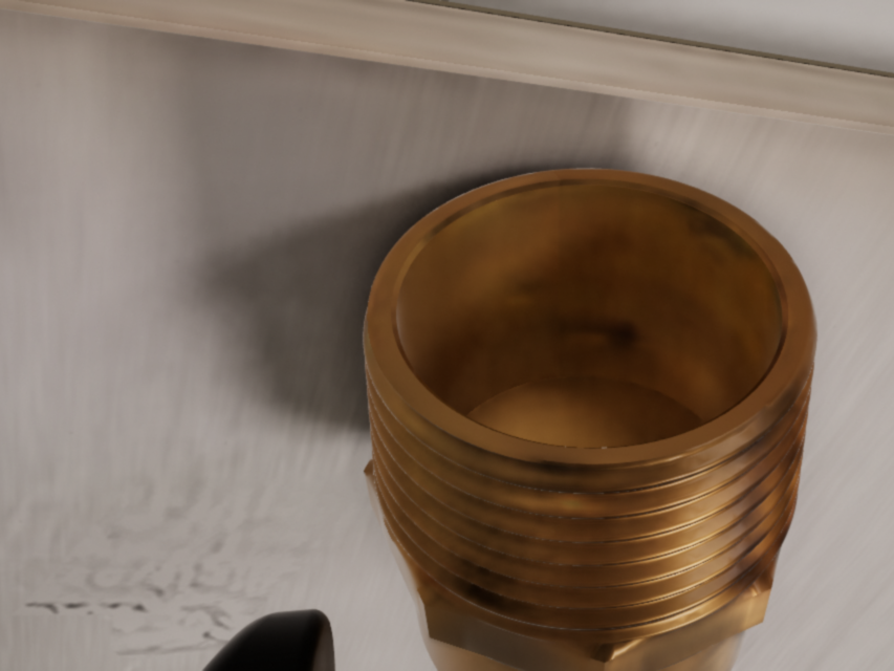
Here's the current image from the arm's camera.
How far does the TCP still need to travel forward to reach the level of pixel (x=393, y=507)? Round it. 1 cm.
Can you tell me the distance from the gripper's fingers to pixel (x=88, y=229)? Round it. 5 cm.
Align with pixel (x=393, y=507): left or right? Left.
